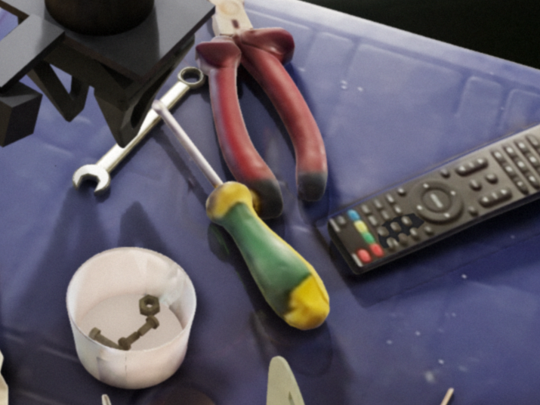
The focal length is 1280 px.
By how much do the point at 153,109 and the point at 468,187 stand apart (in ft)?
0.636

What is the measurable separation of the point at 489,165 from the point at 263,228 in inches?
5.79

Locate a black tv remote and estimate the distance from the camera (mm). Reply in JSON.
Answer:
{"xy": [384, 214], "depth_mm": 731}

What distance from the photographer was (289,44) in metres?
0.805

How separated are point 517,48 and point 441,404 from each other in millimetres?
666

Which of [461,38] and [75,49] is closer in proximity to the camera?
[75,49]

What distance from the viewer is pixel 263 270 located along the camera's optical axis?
2.271ft

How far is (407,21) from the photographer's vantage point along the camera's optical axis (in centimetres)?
119.8

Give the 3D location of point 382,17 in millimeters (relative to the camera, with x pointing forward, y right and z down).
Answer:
(1184, 104, -172)

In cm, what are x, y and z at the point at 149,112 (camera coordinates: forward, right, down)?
(78.0, -7.4, -5.5)

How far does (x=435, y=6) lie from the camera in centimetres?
119.5

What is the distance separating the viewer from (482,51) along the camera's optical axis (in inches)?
49.45

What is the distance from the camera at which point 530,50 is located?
4.172ft

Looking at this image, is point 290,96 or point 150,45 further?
point 290,96

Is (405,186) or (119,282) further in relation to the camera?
(405,186)

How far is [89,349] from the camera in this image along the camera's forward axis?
2.102 ft

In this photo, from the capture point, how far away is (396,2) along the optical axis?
1.185 meters

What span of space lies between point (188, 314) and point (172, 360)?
2.7cm

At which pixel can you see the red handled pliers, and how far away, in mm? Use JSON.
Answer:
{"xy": [254, 53], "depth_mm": 801}
